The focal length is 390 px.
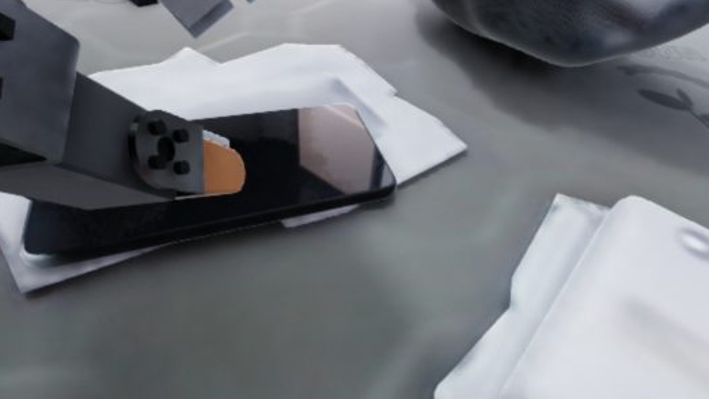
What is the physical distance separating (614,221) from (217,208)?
200 mm

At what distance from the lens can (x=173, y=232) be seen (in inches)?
7.38

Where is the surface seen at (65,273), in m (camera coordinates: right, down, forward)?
(-0.119, 0.030, 0.178)

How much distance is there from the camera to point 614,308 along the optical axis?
0.519 ft

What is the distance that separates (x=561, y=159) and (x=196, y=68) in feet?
0.872

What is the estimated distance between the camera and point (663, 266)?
17.4 centimetres

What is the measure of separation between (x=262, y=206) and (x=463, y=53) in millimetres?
252

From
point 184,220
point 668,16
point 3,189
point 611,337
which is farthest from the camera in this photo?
point 668,16

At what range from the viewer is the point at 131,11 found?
344 mm

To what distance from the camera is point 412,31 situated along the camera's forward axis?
37.0cm

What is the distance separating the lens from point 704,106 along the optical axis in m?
0.326

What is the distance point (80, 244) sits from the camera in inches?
7.06

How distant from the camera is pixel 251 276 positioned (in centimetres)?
18.6

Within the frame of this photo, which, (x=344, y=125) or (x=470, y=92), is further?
(x=470, y=92)

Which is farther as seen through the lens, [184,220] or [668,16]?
[668,16]

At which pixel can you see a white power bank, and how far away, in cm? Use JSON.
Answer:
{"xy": [670, 345], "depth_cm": 14.9}

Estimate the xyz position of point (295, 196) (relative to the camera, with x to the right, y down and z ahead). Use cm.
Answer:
(-2.9, -0.2, 20.6)

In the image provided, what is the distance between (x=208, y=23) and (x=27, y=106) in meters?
0.178
